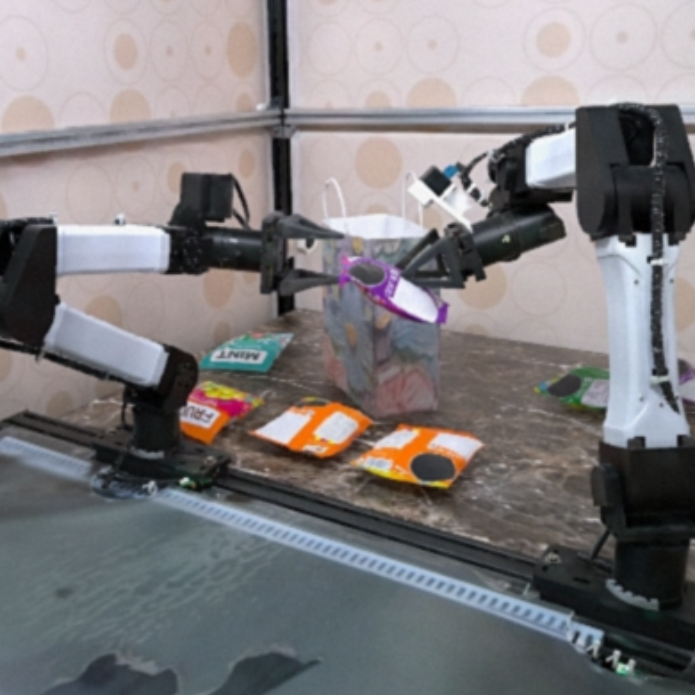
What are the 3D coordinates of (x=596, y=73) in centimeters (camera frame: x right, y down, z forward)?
(42.0, -46.7, 148.8)

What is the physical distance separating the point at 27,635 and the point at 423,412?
27.45 inches

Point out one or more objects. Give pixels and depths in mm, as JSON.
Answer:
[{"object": "green snack bag", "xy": [572, 384], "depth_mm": 1337}, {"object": "purple snack bag", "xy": [367, 273], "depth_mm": 1041}, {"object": "orange snack bag", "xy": [441, 448], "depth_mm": 1111}]

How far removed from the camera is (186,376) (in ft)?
3.55

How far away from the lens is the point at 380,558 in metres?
0.92

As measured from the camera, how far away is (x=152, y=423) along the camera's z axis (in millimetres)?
1079

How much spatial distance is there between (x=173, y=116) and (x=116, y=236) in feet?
2.04

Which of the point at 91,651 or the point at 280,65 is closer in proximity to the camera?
the point at 91,651

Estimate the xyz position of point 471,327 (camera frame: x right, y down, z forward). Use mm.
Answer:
(244, -42, 1735)

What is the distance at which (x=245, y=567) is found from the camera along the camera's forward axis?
0.90m

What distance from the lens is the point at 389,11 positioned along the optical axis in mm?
1626

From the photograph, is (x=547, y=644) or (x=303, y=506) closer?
(x=547, y=644)

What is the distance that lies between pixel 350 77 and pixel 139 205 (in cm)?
52.6

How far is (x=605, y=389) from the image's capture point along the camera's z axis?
1.30 metres

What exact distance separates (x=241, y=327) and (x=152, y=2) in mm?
679

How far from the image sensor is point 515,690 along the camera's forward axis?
2.426 feet

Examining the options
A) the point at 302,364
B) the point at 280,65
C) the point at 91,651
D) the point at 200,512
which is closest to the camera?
the point at 91,651

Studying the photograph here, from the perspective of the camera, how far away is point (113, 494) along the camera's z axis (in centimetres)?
106.2
